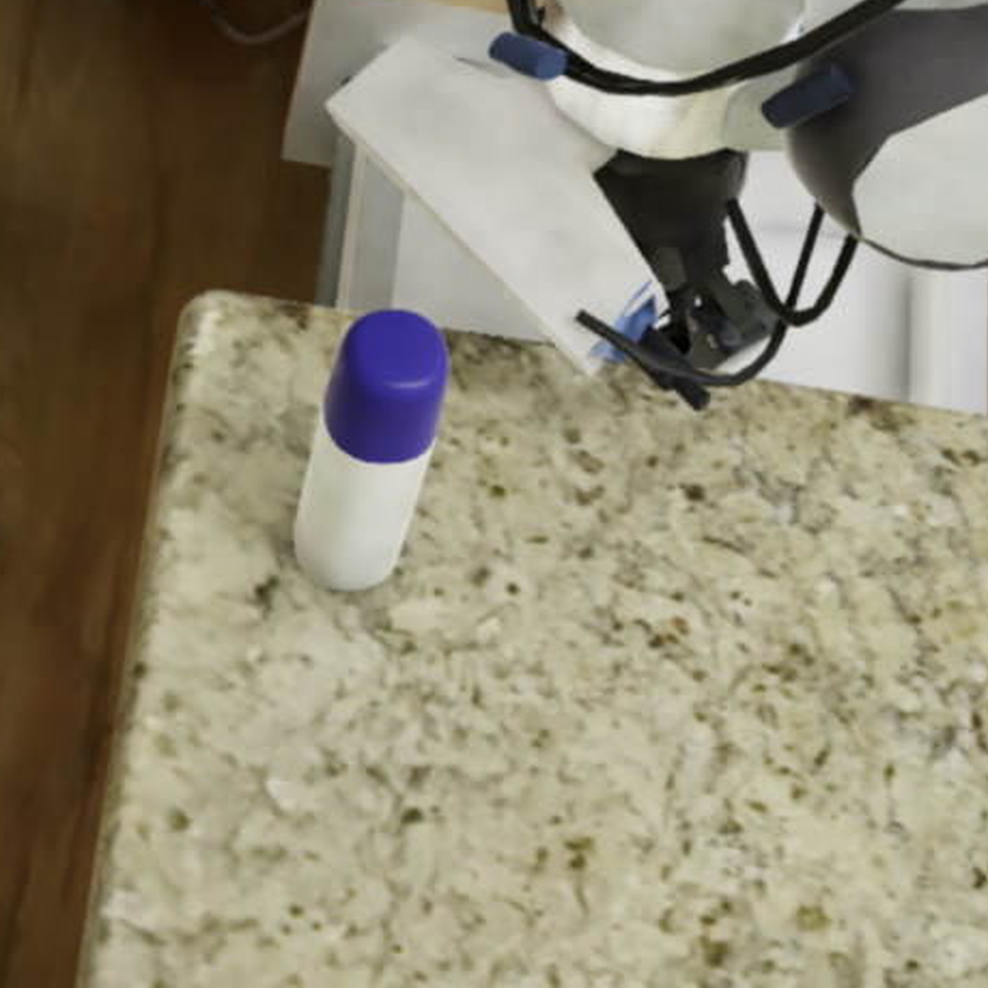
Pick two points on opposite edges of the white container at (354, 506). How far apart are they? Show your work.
Real span ≈ 3.5 cm
Edge pixels: (303, 490), (408, 523)
Apparent span = sqrt((408 - 303)^2 + (523 - 490)^2) = 110 px
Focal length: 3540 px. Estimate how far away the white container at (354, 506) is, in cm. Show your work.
Depth = focal length * real span / apparent span = 3540 * 3.5 / 110 = 112.6 cm
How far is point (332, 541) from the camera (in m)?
1.137
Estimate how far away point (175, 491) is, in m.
1.173
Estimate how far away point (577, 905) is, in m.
1.123
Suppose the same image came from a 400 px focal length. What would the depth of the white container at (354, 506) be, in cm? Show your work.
Depth = focal length * real span / apparent span = 400 * 3.5 / 110 = 12.7 cm
